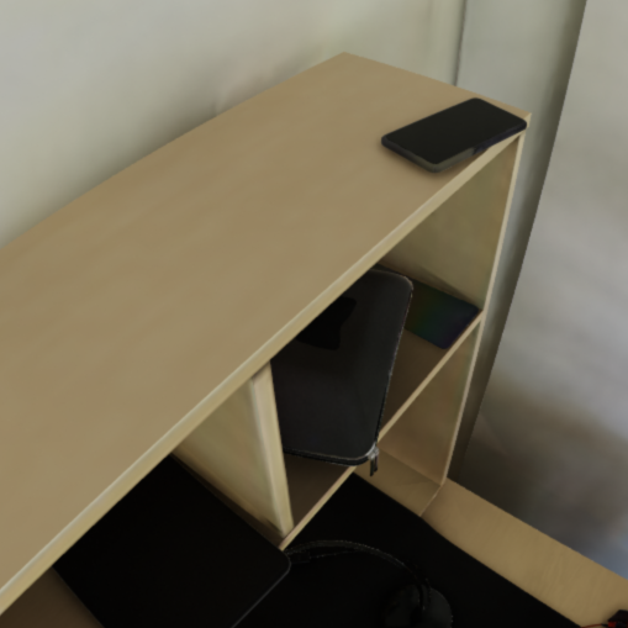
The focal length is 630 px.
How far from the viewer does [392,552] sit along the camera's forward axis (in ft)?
3.433

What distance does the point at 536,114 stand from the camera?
102.0cm

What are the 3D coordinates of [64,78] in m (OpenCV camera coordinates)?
(-0.214, -0.199, 0.484)

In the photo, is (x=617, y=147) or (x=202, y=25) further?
(x=617, y=147)

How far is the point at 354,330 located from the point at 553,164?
0.585 metres

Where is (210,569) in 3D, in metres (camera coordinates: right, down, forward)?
(-0.101, 0.239, 0.557)

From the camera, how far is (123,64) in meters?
0.527

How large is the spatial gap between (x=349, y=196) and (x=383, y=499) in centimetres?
75.8

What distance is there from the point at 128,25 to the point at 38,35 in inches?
3.65

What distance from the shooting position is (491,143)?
0.557 metres

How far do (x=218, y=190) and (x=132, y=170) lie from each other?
0.095 meters

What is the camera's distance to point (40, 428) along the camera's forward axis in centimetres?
35.8

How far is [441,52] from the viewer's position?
99.6 centimetres

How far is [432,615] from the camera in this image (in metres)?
0.957

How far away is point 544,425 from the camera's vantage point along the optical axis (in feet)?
4.583

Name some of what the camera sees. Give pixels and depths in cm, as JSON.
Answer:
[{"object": "black gooseneck stand", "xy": [434, 623], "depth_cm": 94.6}]
